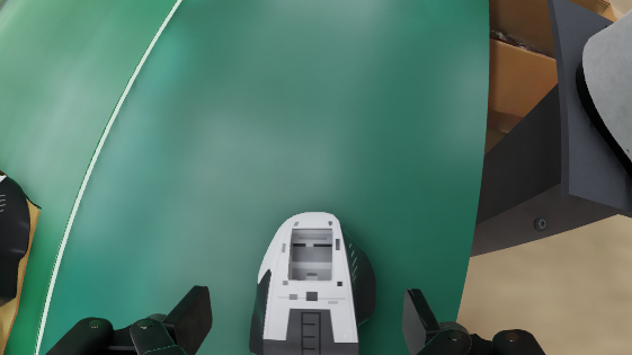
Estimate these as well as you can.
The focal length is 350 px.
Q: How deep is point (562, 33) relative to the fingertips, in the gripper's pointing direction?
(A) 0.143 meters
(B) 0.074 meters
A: A
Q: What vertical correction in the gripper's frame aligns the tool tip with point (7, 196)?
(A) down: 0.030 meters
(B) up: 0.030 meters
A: B
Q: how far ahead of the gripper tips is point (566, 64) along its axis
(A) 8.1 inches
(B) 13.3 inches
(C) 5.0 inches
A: C
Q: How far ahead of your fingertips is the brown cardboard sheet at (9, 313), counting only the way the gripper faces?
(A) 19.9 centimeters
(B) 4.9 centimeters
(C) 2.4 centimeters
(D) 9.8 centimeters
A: C
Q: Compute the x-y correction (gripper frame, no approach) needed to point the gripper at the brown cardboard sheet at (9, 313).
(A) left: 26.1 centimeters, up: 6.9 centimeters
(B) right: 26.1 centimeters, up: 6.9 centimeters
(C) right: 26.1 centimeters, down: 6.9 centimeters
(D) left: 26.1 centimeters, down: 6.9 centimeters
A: D
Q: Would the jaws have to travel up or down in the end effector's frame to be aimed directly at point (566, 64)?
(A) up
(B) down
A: A
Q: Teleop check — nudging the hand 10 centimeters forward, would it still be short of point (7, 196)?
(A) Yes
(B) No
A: B
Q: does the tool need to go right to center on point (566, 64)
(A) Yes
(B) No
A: A
